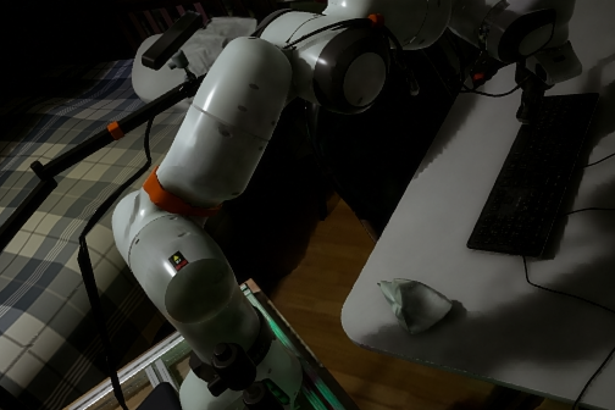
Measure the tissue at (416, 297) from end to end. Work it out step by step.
Physical span ≈ 9.0 cm
Endpoints: (405, 279), (433, 325)
Apparent span = √((433 - 405)² + (325 - 279)²) = 54 px
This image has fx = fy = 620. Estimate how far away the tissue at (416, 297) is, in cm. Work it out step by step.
Distance = focal length · physical span / apparent span = 620 · 9.0 / 54 = 103.3 cm
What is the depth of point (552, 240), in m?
1.092
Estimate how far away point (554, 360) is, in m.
0.935
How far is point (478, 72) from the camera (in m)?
1.120
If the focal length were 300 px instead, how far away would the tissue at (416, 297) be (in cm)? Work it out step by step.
Distance = focal length · physical span / apparent span = 300 · 9.0 / 54 = 50.0 cm
